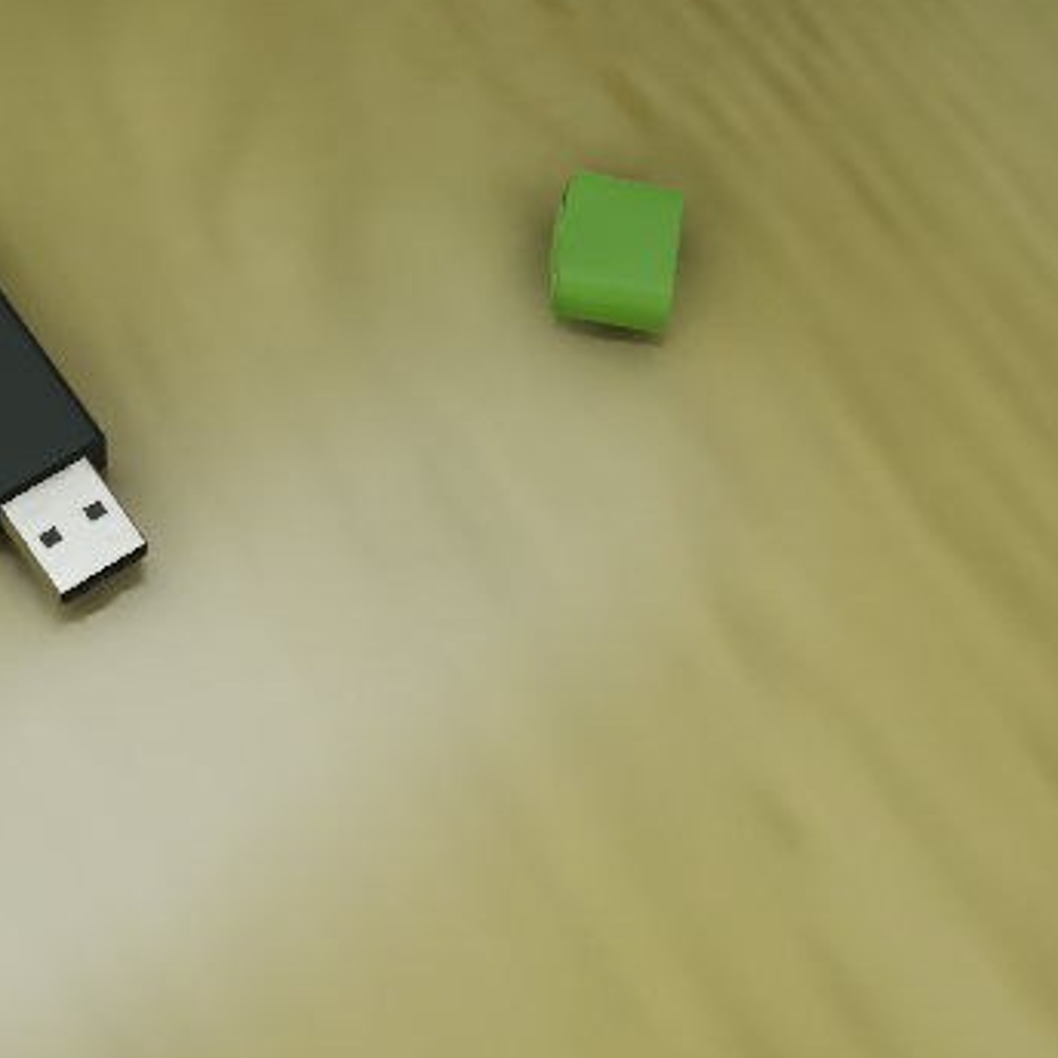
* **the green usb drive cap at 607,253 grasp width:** 1.5 cm
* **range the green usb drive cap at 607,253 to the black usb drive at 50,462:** 7.2 cm
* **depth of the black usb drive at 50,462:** 32.2 cm
